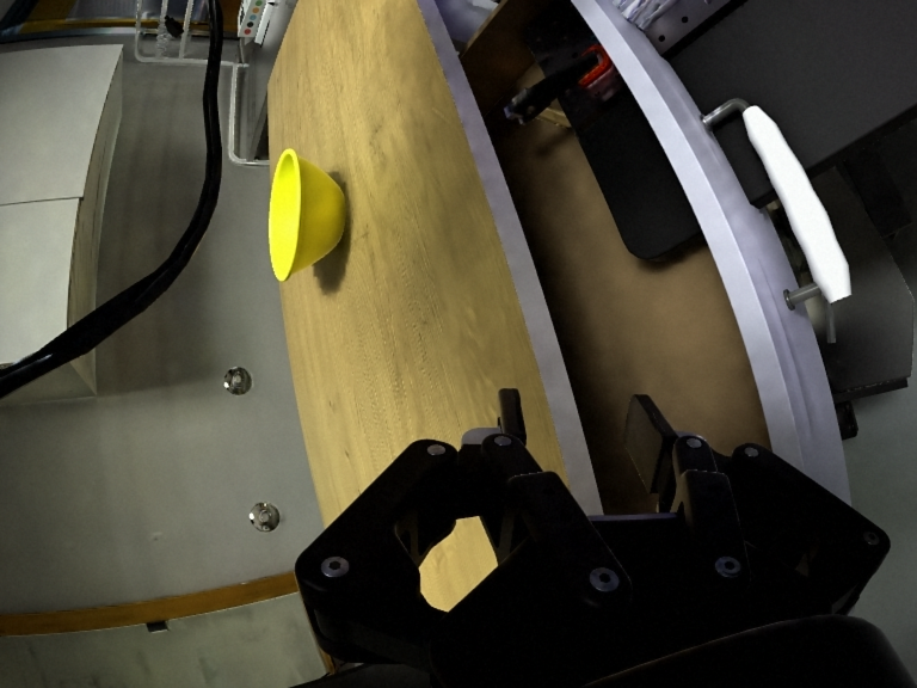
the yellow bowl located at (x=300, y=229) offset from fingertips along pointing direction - 31.6 centimeters.
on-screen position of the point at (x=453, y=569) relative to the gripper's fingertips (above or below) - Below.
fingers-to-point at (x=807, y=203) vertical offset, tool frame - 9.4 centimeters up.
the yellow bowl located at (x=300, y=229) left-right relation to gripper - Left.
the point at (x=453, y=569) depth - 39.3 centimeters.
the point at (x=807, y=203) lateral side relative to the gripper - Right.
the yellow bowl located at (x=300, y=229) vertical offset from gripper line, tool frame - 5.4 centimeters up.
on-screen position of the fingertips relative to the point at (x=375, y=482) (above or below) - Above.
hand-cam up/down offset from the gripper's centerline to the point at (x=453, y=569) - 25.1 centimeters down.
